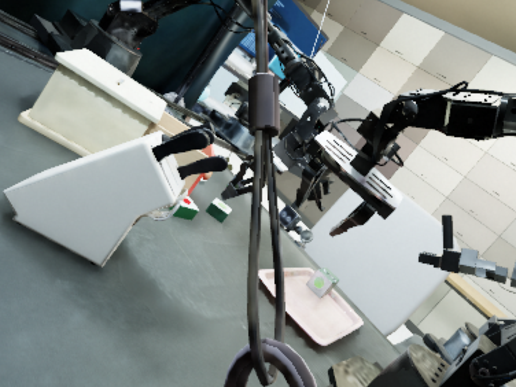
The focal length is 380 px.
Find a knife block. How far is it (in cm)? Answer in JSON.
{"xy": [104, 187], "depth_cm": 35.6}
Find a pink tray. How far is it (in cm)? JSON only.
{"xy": [334, 312], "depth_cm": 68.5}
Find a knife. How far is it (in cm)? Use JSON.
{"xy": [196, 142], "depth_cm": 35.3}
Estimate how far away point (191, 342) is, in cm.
38.2
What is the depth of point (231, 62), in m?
1.679
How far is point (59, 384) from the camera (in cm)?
26.2
